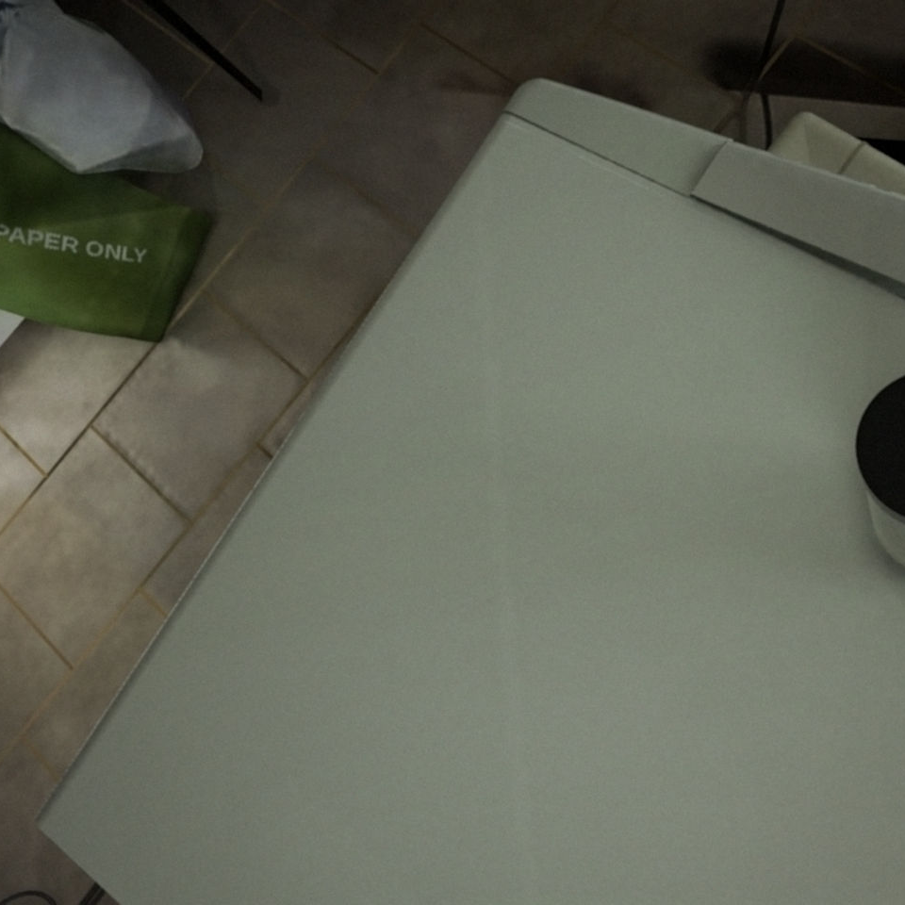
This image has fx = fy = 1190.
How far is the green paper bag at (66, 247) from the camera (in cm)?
187.6
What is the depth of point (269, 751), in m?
0.458
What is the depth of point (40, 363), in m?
2.158
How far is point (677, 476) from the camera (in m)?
0.443
